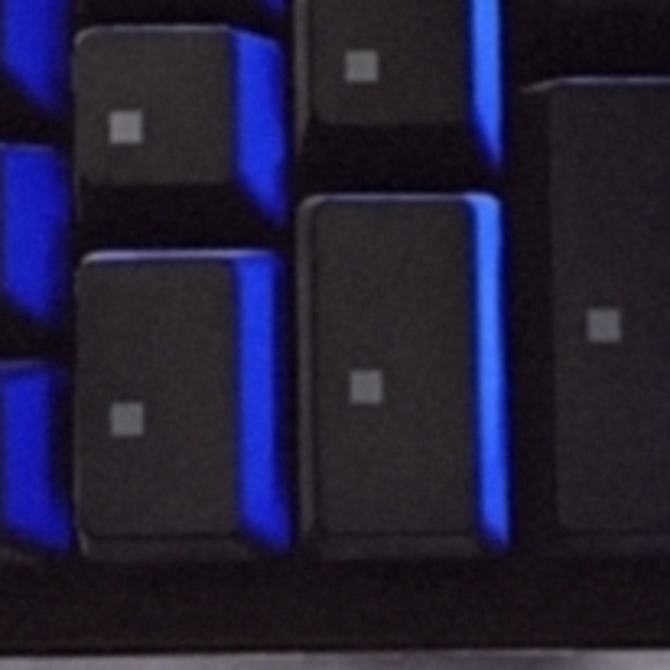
Is point (252, 157) less than 4.9cm away from where the picture was taken? No.
How far away from the viewer does point (1, 216) sit? About 9.6cm.
Quick one: depth of point (404, 281)? About 9.5cm.
I'd like the distance from the camera to point (349, 349). About 9.4cm.
Where along the depth axis is point (395, 391), counting from the camera? About 9.4cm.
